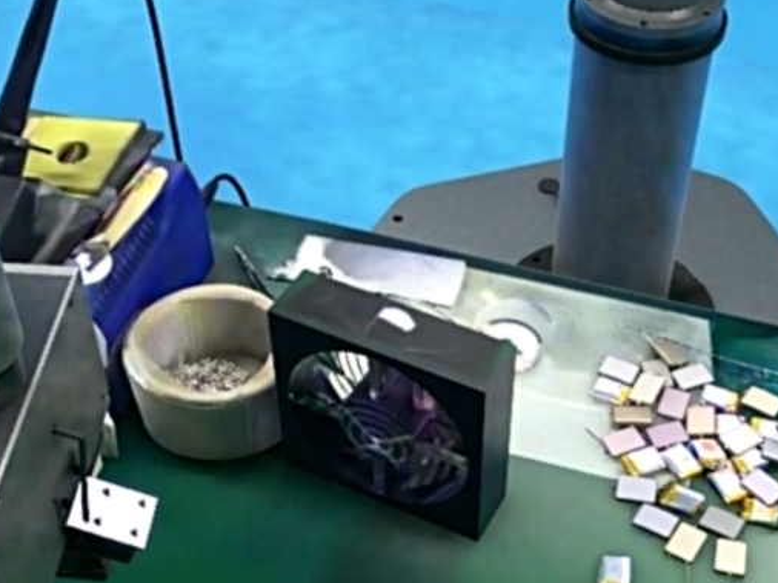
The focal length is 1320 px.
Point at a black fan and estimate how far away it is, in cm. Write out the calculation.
Location: (440, 434)
Edge pixels: (272, 348), (508, 446)
Span in the image = √((508 − 272)² + (446 − 348)²) = 256 px
Physical span ≈ 14.0 cm
Distance from the camera = focal length × physical span / span in the image = 1320 × 14.0 / 256 = 72.2 cm
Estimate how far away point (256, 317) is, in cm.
81.2
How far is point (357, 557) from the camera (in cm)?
74.4
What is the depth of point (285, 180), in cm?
215.0
